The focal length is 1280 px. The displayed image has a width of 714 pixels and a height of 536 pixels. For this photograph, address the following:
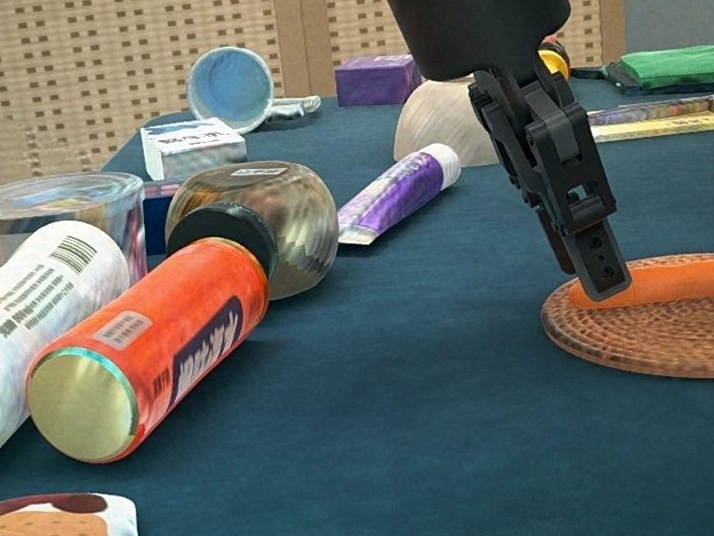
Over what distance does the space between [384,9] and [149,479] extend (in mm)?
1264

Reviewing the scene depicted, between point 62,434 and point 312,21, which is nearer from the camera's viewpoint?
point 62,434

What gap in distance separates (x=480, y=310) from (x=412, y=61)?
2.151 feet

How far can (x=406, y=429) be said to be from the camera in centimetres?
53.4

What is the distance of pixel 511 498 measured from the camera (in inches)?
18.41

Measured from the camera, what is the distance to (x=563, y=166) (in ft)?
1.802

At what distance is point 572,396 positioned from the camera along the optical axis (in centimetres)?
54.8

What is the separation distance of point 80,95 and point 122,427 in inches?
47.82

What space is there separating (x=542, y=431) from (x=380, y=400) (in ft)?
0.261

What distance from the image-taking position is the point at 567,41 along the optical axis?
175.3 cm

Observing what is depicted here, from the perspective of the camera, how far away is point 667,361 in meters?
0.561

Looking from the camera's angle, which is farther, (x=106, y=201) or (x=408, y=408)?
(x=106, y=201)

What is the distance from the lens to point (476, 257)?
75.2 centimetres

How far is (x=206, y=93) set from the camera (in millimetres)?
1265

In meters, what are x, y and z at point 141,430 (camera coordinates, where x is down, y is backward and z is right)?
(0.065, -0.518, -0.087)

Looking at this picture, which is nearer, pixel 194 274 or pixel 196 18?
pixel 194 274

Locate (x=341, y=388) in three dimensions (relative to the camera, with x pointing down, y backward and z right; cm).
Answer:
(5.5, -58.2, -0.7)
